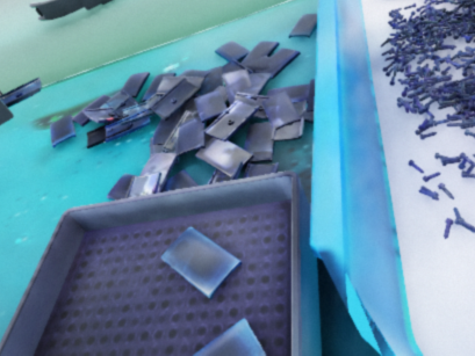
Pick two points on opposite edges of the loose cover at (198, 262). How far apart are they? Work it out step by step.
True size ~ 1.5 cm
Endpoints: (185, 278), (215, 243)
Size in the image = sqrt((215 - 185)**2 + (278 - 243)**2) = 46 px
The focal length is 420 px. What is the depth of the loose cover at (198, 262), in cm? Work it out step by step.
Depth = focal length * true size / size in the image = 420 * 1.5 / 46 = 13.7 cm
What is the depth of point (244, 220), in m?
0.156
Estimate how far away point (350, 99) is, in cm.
16.7
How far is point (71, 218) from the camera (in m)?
0.171
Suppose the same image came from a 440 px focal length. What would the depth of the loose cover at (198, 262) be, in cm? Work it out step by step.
Depth = focal length * true size / size in the image = 440 * 1.5 / 46 = 14.3 cm
